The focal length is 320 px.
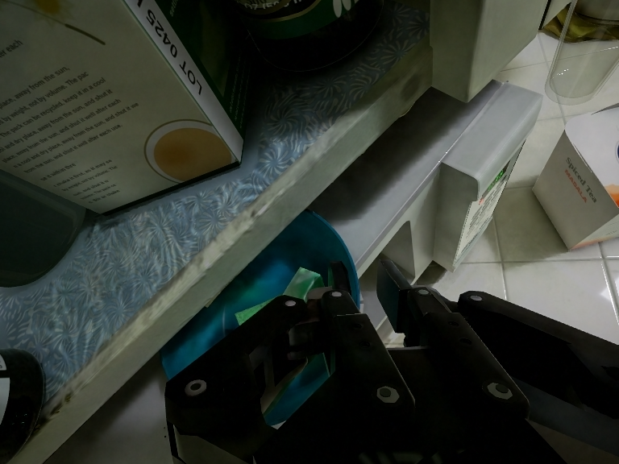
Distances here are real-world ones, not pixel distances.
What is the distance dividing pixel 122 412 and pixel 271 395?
180 millimetres

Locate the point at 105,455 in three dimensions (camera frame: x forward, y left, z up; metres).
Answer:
(0.215, 0.138, -0.151)

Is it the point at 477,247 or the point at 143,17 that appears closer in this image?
the point at 143,17

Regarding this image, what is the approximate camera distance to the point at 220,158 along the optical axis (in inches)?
5.31

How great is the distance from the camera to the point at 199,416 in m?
0.074

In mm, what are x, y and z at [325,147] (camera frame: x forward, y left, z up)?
(131, -6, 35)

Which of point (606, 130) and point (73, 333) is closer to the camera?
point (73, 333)

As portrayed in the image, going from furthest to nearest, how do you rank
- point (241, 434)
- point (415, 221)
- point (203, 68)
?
point (415, 221) > point (203, 68) > point (241, 434)

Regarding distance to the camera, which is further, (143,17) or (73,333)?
(73,333)

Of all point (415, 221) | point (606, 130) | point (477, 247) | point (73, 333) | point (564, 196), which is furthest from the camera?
point (477, 247)

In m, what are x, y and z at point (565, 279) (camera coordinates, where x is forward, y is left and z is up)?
(0.394, -0.317, -0.058)

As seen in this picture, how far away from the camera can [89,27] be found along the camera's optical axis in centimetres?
8.5

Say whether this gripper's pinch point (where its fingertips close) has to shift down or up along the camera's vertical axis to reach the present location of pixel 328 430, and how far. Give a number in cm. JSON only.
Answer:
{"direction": "down", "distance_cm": 1.9}

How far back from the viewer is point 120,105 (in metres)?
0.106

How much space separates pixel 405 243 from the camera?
0.305 metres

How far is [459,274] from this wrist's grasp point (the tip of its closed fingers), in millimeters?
319

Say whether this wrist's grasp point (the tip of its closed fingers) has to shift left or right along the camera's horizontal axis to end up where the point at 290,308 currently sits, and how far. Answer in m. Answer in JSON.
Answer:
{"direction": "left", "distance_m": 0.034}

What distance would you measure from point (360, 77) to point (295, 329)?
108mm

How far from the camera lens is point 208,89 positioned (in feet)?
0.389

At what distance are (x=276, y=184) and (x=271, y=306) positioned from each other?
5.0 cm

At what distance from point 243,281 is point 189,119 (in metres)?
0.137

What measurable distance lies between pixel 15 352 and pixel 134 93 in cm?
11.9

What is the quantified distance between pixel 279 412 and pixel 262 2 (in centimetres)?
17.7

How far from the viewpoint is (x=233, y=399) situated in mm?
75

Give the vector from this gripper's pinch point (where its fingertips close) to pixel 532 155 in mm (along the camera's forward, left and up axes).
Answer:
(289, -297, 137)

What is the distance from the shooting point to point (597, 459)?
3.8cm

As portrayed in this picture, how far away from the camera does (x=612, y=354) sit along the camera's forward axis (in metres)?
0.089
